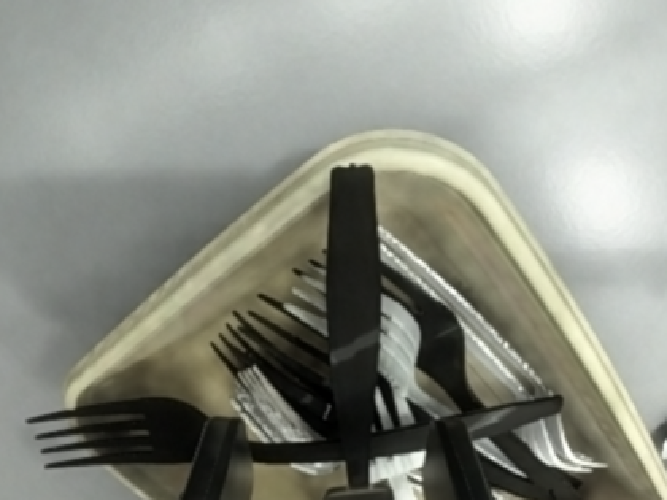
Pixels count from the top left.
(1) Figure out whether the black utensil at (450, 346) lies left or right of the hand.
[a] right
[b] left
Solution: a
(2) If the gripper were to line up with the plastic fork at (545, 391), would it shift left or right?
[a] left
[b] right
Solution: b
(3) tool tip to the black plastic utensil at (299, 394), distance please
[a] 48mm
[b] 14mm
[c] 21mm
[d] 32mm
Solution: a
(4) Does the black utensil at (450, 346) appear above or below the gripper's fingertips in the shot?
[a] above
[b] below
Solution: a
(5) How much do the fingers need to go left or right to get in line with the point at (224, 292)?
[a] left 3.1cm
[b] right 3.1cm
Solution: a
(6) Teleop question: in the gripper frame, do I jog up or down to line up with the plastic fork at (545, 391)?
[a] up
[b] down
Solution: b
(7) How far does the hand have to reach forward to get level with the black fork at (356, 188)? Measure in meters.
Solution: 0.012m
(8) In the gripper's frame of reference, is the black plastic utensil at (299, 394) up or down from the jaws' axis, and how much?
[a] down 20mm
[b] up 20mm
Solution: a
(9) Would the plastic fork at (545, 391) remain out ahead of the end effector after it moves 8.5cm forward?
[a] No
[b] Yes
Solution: a
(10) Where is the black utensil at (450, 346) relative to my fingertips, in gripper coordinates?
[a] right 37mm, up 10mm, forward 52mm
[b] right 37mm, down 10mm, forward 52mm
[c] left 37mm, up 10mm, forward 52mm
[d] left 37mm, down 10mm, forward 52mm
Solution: b
